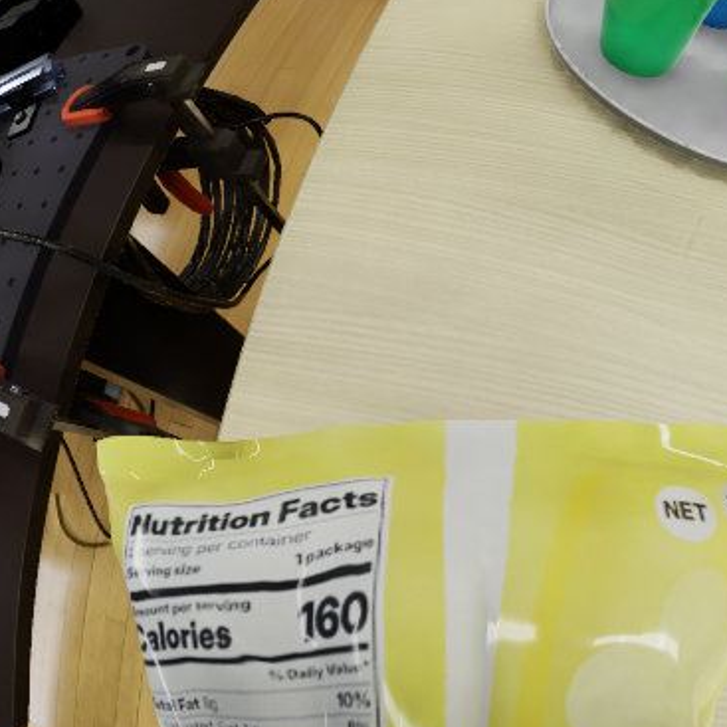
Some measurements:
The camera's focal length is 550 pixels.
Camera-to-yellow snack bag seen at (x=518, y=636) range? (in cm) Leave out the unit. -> 6.5
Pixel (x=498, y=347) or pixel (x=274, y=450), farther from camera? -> pixel (x=498, y=347)
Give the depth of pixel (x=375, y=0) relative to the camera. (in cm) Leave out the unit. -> 138.7
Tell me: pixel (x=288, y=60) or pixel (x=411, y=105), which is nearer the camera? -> pixel (x=411, y=105)
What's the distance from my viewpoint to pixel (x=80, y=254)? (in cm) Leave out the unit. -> 27.0
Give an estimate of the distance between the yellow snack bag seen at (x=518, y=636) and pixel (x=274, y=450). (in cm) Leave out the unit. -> 5.3
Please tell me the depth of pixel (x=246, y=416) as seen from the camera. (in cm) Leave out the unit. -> 30.6
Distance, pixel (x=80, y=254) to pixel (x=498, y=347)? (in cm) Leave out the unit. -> 23.2
